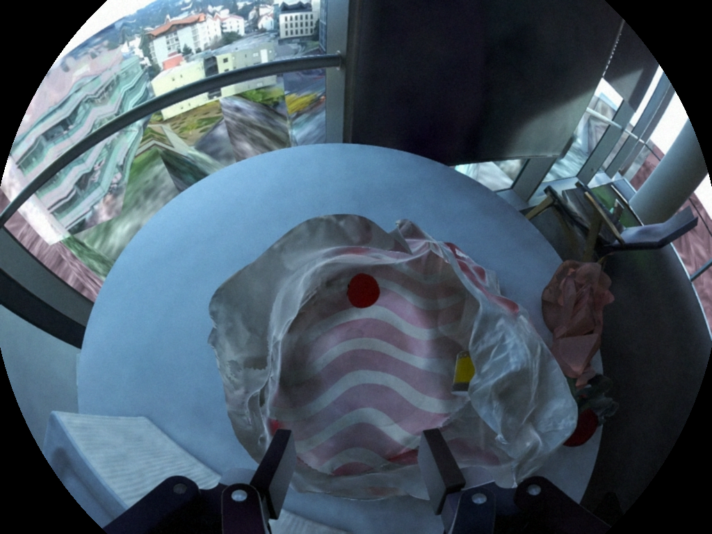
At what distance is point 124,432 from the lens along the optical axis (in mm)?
154

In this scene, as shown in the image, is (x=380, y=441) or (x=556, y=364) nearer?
(x=556, y=364)

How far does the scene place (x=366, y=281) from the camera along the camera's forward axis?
312mm

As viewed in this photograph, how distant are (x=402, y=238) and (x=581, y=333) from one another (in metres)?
0.334

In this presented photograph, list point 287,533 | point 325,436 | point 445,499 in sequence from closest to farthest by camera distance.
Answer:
point 445,499 → point 287,533 → point 325,436

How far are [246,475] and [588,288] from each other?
0.442m

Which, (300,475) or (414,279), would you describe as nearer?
(300,475)

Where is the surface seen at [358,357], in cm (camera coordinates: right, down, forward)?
(0.3, 11.5, 30.4)

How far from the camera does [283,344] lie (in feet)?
0.973

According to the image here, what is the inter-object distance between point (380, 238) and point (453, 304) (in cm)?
22.0

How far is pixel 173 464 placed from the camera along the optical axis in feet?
0.545

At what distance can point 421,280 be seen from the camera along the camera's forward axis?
0.368 meters

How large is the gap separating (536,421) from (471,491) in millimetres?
174

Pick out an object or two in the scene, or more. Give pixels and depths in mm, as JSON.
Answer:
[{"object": "small red ball", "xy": [359, 295], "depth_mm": 308}]

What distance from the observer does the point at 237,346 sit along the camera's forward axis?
0.170m

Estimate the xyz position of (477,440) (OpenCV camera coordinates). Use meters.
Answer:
(0.135, 0.193, 0.210)

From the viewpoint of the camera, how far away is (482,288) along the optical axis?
220 millimetres

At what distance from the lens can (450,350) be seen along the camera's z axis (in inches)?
12.33
